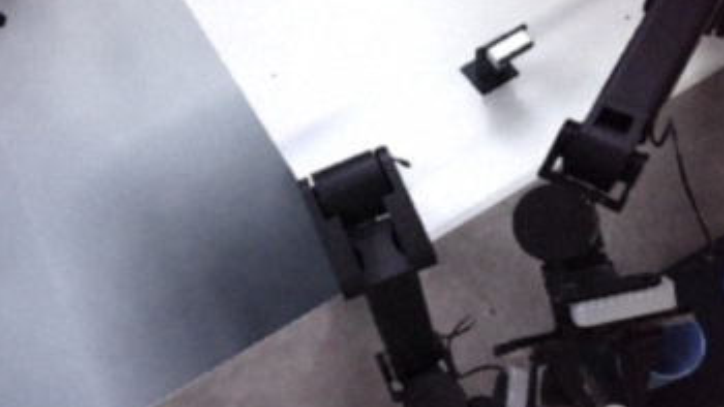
Input: 60 centimetres — is point (334, 395) closer than that to the camera?
Output: nope
Input: 80 centimetres — is point (369, 3) closer than that to the camera?
Output: nope
Input: 300 centimetres — is point (121, 296) closer than that to the camera?
Output: yep
Input: 140 centimetres — is point (667, 60) closer than that to the camera?
Output: yep
Input: 450 centimetres — is point (300, 261) closer than that to the camera?
Output: yep
Input: 300 centimetres — is point (166, 232) closer than that to the camera?
Output: yep
Input: Checking: how far is point (460, 193) from my camera right now (cm)?
Output: Depth: 102.9 centimetres.
